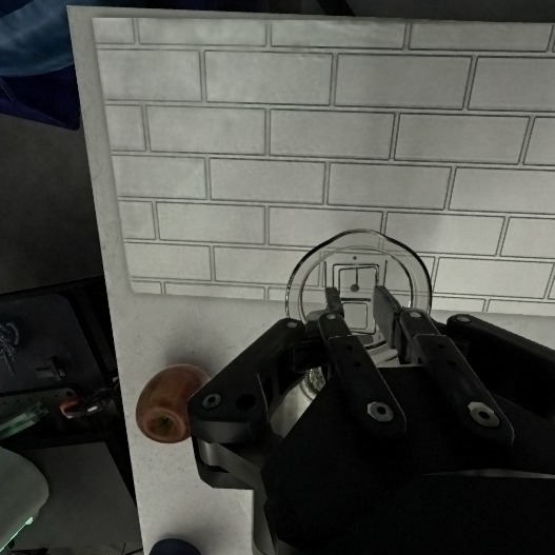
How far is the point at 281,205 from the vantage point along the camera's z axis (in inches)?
8.56

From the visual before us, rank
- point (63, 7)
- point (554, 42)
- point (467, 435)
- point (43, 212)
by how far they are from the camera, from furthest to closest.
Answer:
point (43, 212) > point (63, 7) > point (554, 42) > point (467, 435)

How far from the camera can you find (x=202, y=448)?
0.083 metres

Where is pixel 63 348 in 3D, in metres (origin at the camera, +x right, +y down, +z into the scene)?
(-0.351, 0.112, 0.477)

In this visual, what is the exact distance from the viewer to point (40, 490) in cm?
50.9

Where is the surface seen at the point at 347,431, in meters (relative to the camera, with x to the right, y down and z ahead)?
(0.019, 0.039, 0.071)

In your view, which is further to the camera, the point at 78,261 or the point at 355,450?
the point at 78,261

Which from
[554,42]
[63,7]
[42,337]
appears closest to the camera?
[554,42]

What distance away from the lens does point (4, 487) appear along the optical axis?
475mm

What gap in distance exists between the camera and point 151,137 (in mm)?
211

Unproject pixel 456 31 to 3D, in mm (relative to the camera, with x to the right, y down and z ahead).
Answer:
(126, -173, 159)

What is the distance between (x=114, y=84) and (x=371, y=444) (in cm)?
27.8

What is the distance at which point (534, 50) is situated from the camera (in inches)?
6.15

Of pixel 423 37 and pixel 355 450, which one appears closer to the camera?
pixel 355 450

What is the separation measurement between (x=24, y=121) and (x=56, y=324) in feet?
3.797

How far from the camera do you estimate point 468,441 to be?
63mm

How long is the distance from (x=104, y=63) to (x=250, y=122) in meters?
0.119

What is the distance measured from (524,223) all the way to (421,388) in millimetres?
210

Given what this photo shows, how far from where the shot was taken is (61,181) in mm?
1156

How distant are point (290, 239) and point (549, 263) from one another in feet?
0.725

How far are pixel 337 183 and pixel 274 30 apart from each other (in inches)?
4.66

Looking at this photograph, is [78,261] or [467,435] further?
[78,261]

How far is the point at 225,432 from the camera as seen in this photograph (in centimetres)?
7.7
